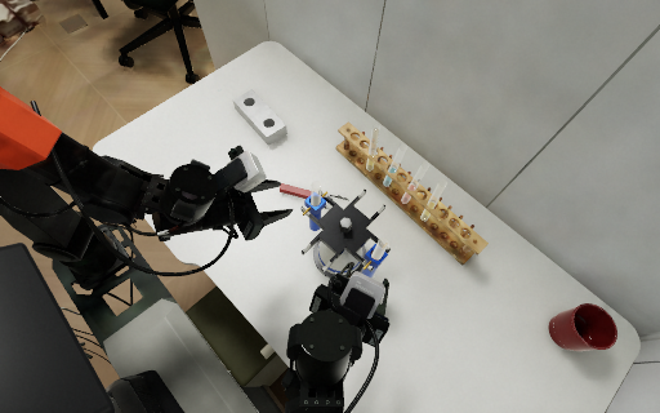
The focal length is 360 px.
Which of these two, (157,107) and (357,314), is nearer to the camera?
(357,314)

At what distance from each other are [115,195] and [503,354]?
73.5cm

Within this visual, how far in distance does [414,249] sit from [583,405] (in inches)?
16.61

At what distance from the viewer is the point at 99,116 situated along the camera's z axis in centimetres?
186.7

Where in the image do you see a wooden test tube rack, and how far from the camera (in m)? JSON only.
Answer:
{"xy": [449, 235], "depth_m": 0.817}

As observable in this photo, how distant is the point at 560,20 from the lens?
50.7cm

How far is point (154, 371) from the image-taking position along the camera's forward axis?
644 mm

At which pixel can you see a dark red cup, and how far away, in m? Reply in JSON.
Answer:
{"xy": [584, 336], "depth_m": 0.734}

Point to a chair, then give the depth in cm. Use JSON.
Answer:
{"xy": [168, 8], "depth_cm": 159.6}

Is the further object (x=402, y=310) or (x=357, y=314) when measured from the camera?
(x=402, y=310)

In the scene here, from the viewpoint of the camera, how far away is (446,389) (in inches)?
27.26

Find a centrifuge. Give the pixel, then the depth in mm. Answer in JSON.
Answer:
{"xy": [339, 249], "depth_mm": 646}

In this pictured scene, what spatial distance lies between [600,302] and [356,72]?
75.4cm

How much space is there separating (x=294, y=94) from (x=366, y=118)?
0.209 meters

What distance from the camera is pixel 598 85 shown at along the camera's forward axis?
52.4cm

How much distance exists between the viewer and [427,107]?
808 mm

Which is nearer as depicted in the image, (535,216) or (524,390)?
(524,390)

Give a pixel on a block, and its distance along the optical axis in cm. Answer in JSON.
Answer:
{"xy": [270, 133], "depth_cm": 89.4}

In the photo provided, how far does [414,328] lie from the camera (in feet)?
2.424

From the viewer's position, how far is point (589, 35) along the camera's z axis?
49.3 centimetres

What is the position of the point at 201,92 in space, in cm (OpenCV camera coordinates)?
(-34.8, -30.9, 98.9)

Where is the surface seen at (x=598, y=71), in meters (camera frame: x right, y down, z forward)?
(0.378, -0.189, 0.513)
